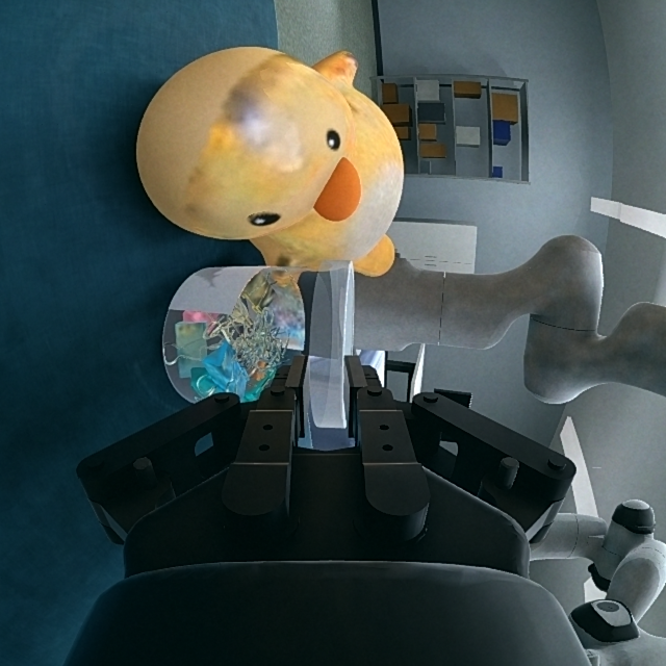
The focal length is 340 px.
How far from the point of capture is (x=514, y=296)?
40.5cm

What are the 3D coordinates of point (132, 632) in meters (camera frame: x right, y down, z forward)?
(-0.017, 0.026, 0.017)

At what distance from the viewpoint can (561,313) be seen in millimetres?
384

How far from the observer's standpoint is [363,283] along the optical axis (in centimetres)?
46.9

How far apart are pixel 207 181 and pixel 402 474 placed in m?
0.111

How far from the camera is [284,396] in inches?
4.34

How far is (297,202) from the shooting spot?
0.415 ft

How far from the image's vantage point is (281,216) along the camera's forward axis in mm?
131

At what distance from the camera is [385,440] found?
3.05 inches

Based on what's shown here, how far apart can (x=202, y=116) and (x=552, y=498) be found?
0.155m

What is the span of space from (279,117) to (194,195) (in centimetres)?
4.3

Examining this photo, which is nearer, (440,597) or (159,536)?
(440,597)

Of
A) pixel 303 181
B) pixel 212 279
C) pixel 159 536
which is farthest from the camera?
pixel 212 279

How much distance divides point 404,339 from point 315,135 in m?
0.404

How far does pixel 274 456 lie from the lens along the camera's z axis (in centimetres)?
7.1

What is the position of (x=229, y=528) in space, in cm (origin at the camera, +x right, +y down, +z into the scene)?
(-2.0, 3.7, 5.5)

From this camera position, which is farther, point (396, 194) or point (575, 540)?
point (575, 540)
